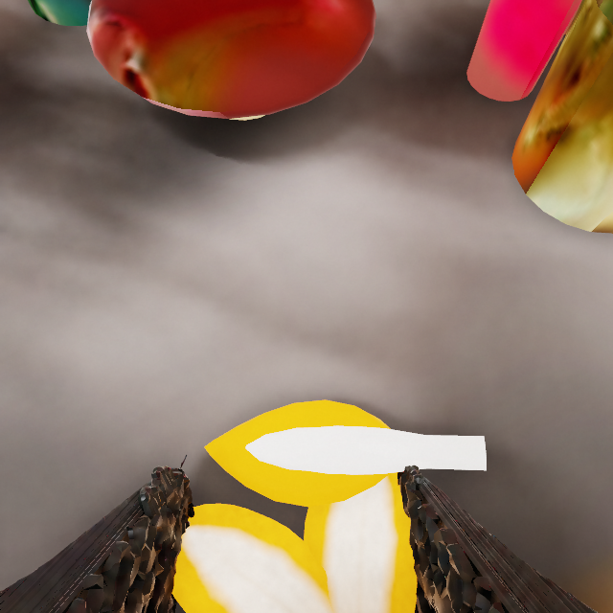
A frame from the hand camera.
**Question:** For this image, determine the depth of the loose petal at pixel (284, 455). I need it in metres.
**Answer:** 0.095

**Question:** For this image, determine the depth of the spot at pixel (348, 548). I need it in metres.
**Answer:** 0.087

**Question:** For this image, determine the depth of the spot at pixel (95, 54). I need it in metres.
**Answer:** 0.110

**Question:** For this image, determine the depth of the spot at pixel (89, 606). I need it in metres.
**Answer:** 0.054

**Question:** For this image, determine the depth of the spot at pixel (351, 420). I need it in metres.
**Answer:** 0.099

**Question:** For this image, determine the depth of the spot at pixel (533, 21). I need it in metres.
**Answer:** 0.132

